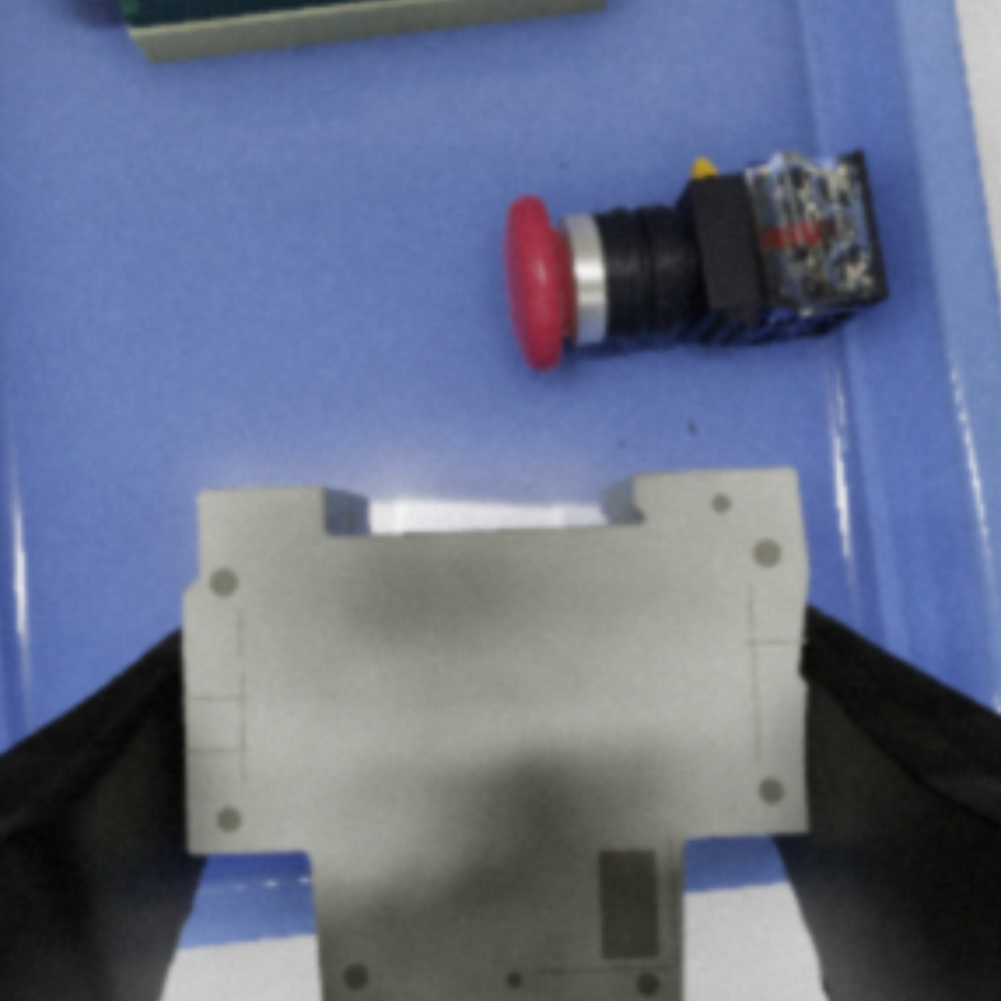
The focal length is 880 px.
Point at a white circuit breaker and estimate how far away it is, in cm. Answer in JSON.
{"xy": [470, 782], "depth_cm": 10.1}
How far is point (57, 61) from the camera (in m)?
0.228
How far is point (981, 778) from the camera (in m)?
0.076
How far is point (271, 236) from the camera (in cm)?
22.4
